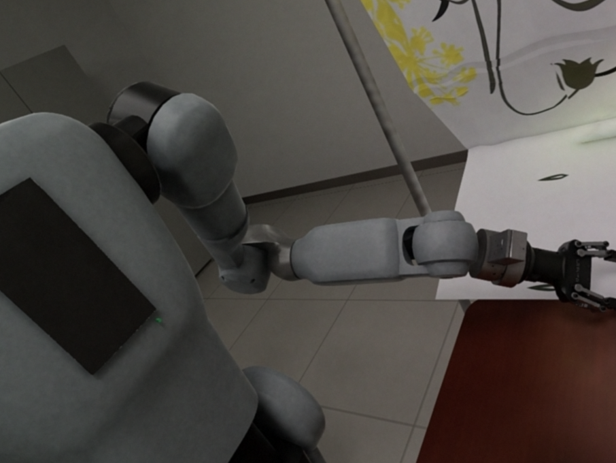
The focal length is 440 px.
How far off is the point at (353, 448) from whoever took this picture? Say it as you would aloud.
One hundred fifty-eight centimetres.
How far off is the point at (469, 153) from whoever took this picture? Say it as you would aloud.
One hundred six centimetres.
How far off is the point at (322, 258) from whoever took this picture? Say it as you would aloud.
Seventy-one centimetres.
How far off is the point at (279, 240) from whoever took this picture? Say it as you would aloud.
Seventy-seven centimetres.
How far off is the point at (98, 128) from whoever took this picture? Say it as you would aloud.
Forty-four centimetres.
